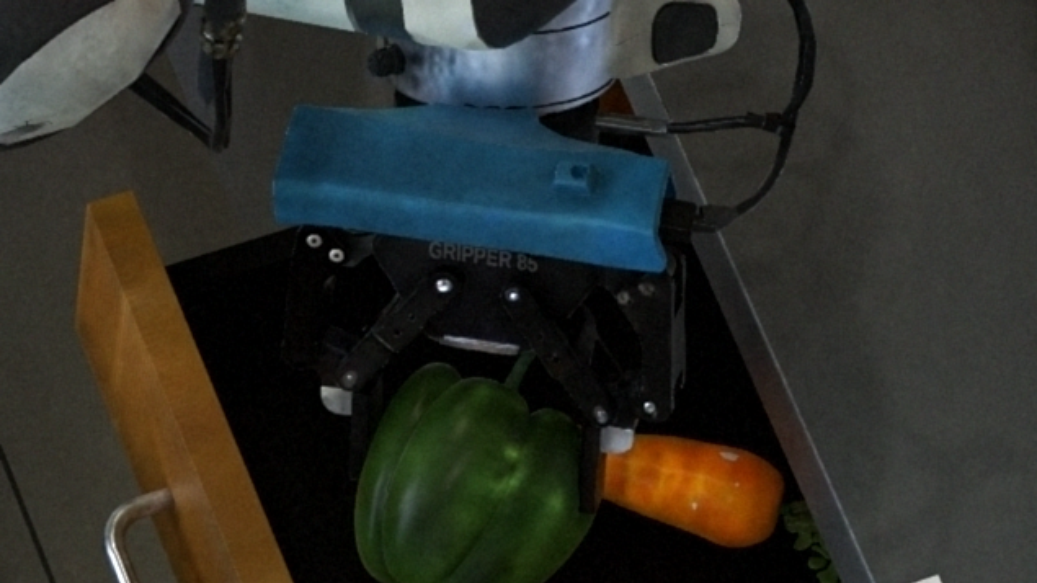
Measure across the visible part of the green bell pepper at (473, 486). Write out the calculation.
True span ≈ 8.2 cm
Opposite edges: (356, 502), (577, 473)
Span in the image = √((577 − 356)² + (502 − 473)²) = 223 px
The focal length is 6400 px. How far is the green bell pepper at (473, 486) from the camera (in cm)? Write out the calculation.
Depth = focal length × true span ÷ span in the image = 6400 × 8.2 ÷ 223 = 235.3 cm
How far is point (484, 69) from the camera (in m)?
2.244
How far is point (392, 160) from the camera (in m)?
2.217
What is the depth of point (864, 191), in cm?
244.0
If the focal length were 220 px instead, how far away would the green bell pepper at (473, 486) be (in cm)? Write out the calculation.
Depth = focal length × true span ÷ span in the image = 220 × 8.2 ÷ 223 = 8.1 cm
